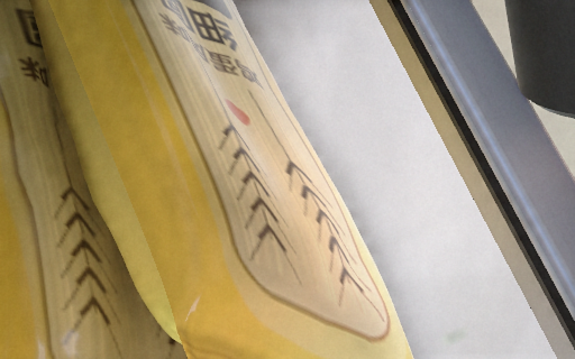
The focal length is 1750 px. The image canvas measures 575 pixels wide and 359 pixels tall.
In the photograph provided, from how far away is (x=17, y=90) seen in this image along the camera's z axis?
451mm

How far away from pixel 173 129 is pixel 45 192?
0.035 meters

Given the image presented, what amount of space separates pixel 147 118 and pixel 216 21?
81 millimetres

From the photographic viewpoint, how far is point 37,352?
398 mm

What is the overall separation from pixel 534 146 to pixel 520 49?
14.0 cm

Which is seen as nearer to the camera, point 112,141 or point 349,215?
point 112,141

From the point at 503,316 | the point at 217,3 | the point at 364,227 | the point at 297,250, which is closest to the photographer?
the point at 297,250

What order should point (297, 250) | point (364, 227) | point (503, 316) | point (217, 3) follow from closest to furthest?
point (297, 250) → point (503, 316) → point (364, 227) → point (217, 3)

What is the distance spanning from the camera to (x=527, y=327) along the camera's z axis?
0.450m

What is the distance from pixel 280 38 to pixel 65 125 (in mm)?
100

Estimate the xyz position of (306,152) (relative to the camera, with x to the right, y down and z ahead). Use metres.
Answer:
(0.005, -0.008, 0.479)

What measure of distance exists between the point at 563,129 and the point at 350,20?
1332mm

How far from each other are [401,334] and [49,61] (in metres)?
0.118

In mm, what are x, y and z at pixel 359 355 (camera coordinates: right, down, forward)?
(17, 42, 421)

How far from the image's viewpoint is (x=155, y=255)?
400 millimetres

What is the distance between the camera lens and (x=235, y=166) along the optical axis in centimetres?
42.8

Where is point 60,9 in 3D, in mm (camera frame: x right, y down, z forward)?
(-60, -45, 466)

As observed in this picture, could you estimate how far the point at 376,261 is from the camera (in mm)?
476

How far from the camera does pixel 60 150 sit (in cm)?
44.7

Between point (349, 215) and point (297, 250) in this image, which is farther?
point (349, 215)

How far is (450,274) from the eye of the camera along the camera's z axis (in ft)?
1.529

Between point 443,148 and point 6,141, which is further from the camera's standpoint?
point 443,148

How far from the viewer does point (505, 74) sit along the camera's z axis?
51.6cm
